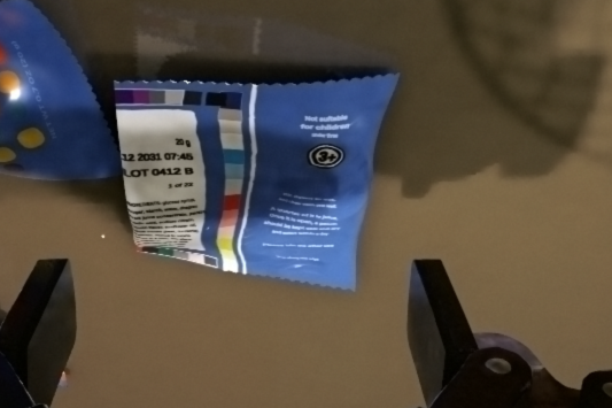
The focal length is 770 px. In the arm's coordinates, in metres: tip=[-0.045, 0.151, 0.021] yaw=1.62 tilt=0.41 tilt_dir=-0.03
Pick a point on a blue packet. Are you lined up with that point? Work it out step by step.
Blue packet: pixel (293, 162)
Going straight down, the gripper lands at: (247, 185)
Gap right in the picture ~ 0.013 m
Gap up in the picture ~ 0.011 m
Picture right, in the arm's axes = (cos(yaw), sin(yaw)) = (cos(1.62), sin(1.62)) = (-0.049, 0.999)
Picture up, in the arm's axes = (-sin(yaw), cos(yaw)) = (-0.999, -0.049)
Move = gap right * picture right + gap up * picture up = 0.013 * (-0.049, 0.999) + 0.011 * (-0.999, -0.049) = (-0.012, 0.012) m
Target = tip + move = (-0.045, 0.151) + (-0.012, 0.012) = (-0.057, 0.163) m
Length of the move = sqrt((-0.012)**2 + 0.012**2) = 0.017 m
Lined up (within 0.02 m)? 0.017 < 0.02, so yes
